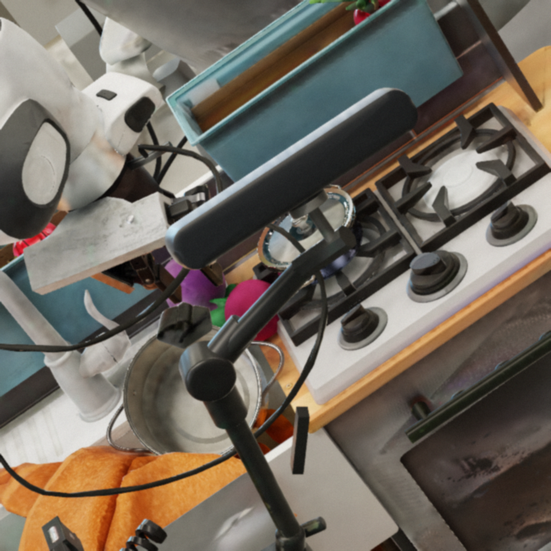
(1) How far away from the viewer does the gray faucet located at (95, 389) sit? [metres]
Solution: ~1.98m
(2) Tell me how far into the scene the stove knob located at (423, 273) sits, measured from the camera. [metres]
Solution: ~1.83m
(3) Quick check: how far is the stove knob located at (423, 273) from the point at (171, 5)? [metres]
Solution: ~0.45m
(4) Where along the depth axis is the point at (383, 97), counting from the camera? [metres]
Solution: ~1.28m
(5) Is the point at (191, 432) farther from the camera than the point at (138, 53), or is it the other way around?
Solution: the point at (138, 53)
